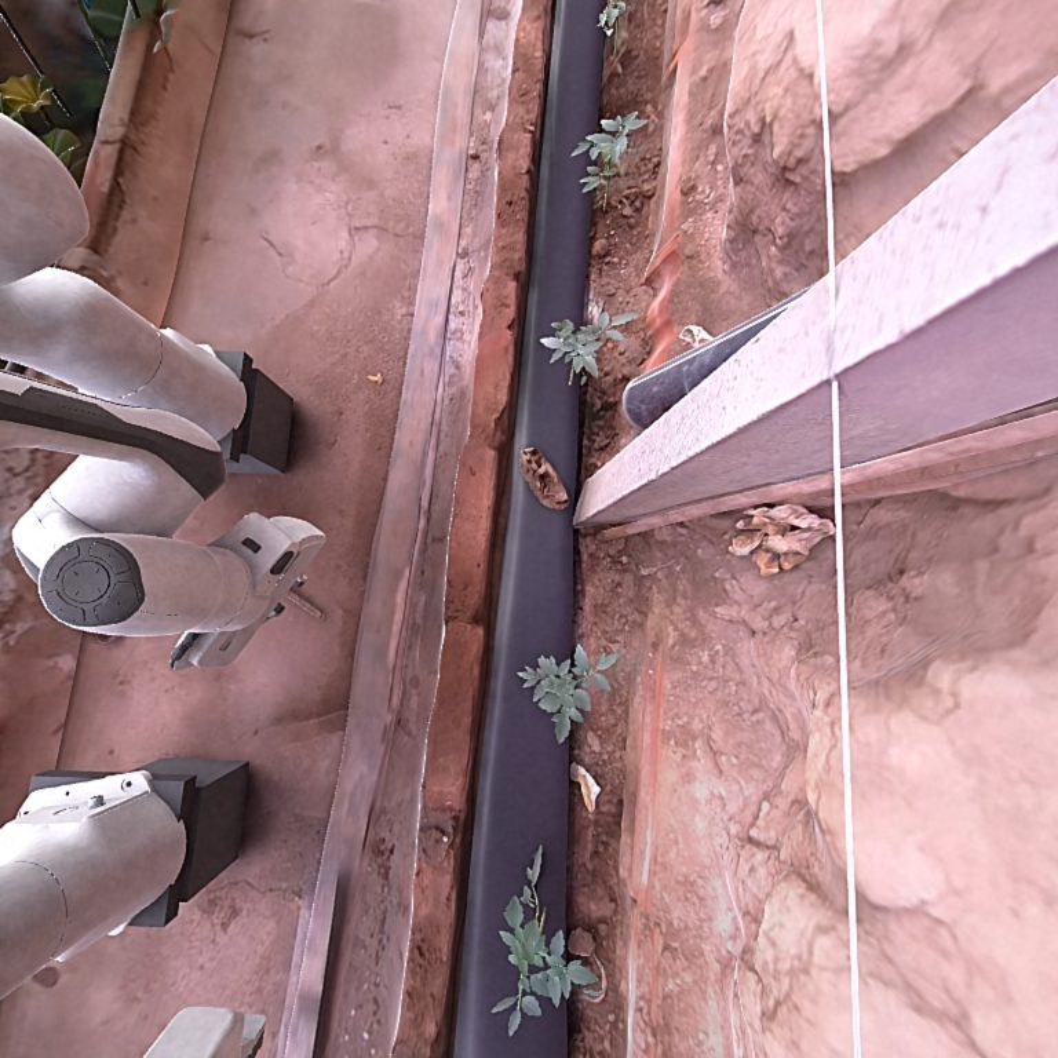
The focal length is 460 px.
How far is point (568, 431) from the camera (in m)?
0.68
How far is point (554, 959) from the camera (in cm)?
48.5
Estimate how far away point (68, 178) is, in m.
0.38
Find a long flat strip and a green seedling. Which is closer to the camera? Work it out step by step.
Long flat strip: at (433, 313), depth ≈ 82.8 cm
Green seedling: at (615, 150), depth ≈ 65.9 cm
Depths: 65.9 < 82.8
Closer to the camera: green seedling
